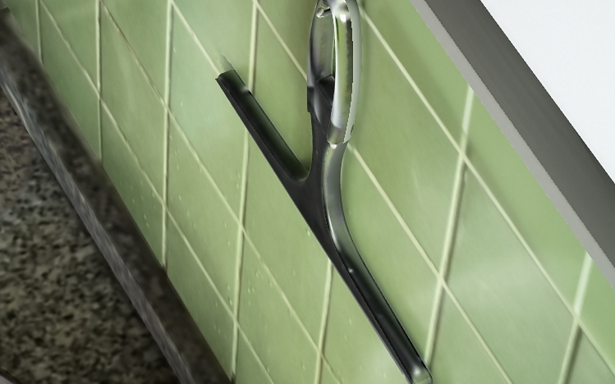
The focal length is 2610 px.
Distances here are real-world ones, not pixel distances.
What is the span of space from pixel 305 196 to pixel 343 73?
0.460 feet

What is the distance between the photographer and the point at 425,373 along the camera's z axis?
140.0cm

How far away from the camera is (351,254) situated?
1434mm

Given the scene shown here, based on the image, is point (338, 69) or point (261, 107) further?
point (261, 107)

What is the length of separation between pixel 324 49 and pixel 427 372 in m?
0.186

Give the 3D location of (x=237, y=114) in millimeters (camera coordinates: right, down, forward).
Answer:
(-40, -45, 1510)

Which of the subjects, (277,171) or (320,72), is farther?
(277,171)

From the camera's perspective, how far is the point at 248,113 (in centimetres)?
149.6

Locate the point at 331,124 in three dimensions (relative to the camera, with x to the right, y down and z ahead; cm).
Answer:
(1.2, -3.5, 136.4)

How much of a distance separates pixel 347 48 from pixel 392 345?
184 mm

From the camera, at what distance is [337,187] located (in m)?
1.423

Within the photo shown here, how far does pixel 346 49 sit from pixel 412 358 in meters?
0.188

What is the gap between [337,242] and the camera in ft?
4.707

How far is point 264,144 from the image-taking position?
4.868ft

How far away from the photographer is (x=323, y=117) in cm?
137.7

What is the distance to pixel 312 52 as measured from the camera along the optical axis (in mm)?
1353
